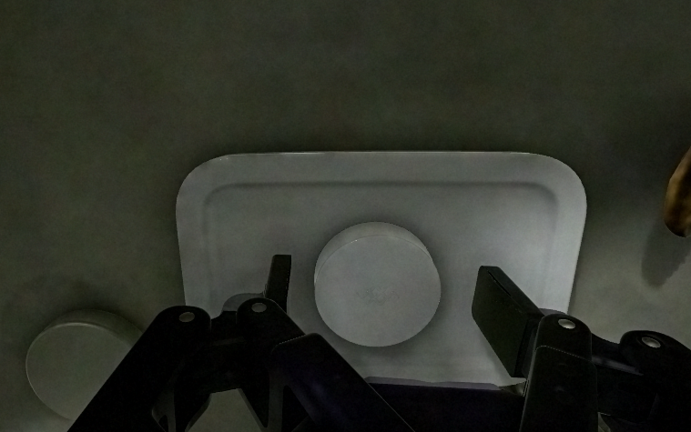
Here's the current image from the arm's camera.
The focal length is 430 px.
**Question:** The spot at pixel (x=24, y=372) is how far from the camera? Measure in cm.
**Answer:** I'd say 22.3 centimeters.

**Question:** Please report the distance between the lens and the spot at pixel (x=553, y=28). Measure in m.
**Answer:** It's 0.183 meters away.

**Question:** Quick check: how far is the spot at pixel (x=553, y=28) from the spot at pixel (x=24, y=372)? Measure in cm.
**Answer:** Straight line: 31.2 centimeters.

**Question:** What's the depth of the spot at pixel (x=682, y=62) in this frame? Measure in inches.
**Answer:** It's about 7.5 inches away.

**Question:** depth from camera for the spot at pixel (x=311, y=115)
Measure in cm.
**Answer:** 18.9 centimeters, roughly.

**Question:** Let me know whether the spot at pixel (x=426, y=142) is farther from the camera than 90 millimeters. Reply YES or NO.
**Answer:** YES

